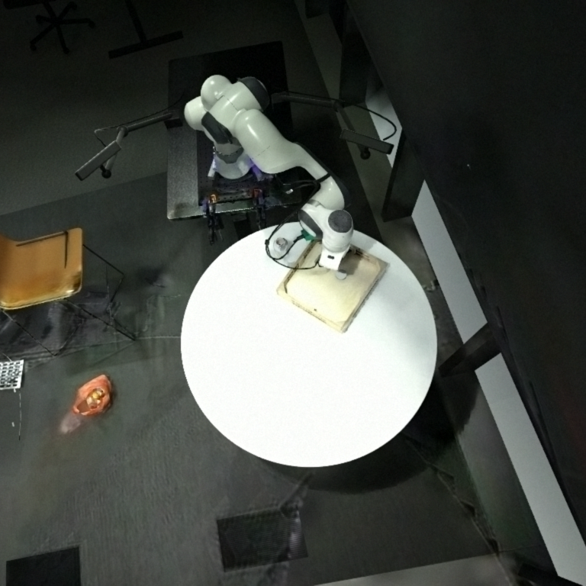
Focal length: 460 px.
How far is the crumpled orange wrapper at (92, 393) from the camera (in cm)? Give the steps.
Actual size ≈ 23.1 cm
Edge pixels: (89, 415), (96, 377)
Size in pixels = √((96 - 89)² + (415 - 377)²) = 39 px
Distance = focal length × actual size / size in pixels = 460 × 23.1 / 39 = 272.5 cm
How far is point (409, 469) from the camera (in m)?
2.354
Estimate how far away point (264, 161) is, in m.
1.291
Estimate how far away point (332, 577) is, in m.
2.234
